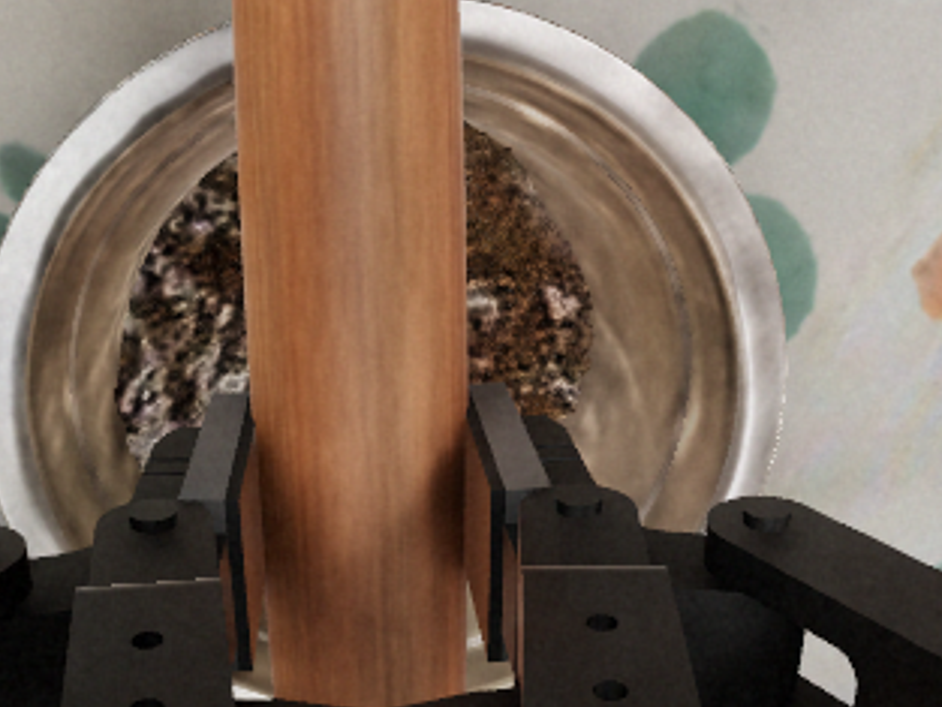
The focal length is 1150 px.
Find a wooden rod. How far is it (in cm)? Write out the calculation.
Position in the image: (344, 22)
Edges: (235, 107), (462, 99)
Size in the image = √((462 − 235)² + (107 − 99)²) = 227 px
Actual size ≈ 2.6 cm
Distance = focal length × actual size / size in the image = 1150 × 2.6 / 227 = 13.2 cm
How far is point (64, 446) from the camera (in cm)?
19.1
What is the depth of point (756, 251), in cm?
17.7
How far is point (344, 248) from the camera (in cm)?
12.8
